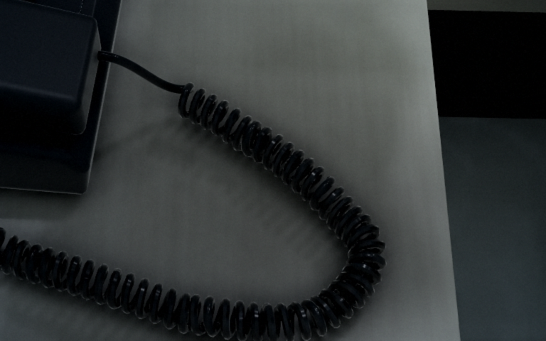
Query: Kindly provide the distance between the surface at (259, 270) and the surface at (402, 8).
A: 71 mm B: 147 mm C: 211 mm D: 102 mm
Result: B
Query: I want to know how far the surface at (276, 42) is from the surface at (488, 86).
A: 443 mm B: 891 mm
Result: A
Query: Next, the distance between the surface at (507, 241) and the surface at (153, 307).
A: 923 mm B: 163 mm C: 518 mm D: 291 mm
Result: C
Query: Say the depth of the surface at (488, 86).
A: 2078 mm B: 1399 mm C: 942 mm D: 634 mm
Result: C
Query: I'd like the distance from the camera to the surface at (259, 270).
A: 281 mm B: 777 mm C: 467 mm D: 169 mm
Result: C
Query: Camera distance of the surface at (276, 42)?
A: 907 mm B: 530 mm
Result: B
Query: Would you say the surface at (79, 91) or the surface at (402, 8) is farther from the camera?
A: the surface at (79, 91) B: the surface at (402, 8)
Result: B
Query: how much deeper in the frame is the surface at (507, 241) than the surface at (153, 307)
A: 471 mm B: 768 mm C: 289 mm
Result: A
